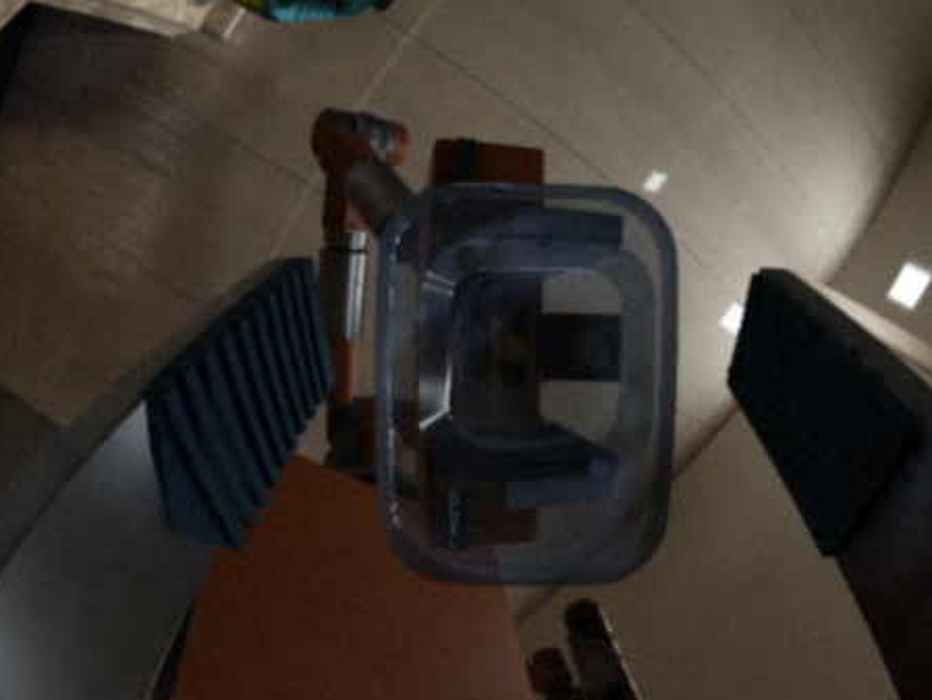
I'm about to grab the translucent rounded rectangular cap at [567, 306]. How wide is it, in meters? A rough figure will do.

Around 0.05 m across.

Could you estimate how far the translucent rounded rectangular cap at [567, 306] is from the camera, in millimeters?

The depth is 97 mm.

